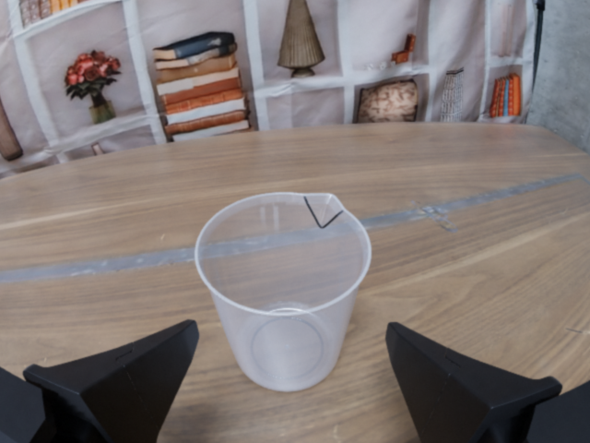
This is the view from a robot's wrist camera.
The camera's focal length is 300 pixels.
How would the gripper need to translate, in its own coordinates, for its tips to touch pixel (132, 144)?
Left by 280mm; up by 61mm; forward by 337mm.
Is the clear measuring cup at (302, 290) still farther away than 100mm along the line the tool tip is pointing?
No.
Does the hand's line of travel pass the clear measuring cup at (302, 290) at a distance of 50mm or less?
Yes.
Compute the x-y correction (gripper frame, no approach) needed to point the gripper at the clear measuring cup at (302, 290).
Right by 4mm; down by 21mm.
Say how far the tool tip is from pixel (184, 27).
About 419mm.
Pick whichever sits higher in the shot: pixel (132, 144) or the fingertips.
Pixel (132, 144).
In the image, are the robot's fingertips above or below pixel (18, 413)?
Above.
